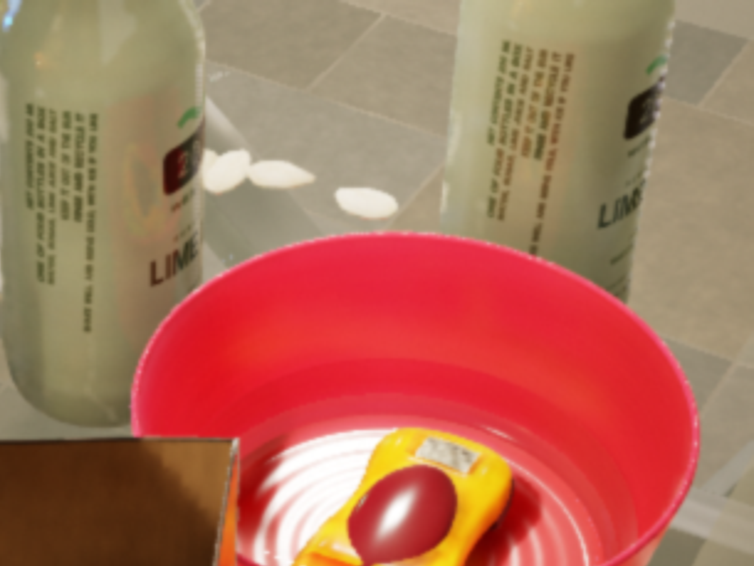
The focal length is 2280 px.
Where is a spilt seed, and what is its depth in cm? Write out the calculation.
Pixel: (359, 206)
Opposite edges: (338, 203), (397, 203)
Size in pixels = 397 - 338 = 59 px
Physical size ≈ 1.6 cm
Depth = focal length × physical size / size in pixels = 2280 × 1.6 / 59 = 61.8 cm
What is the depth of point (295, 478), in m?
0.534
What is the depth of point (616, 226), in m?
0.541
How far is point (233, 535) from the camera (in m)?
0.394
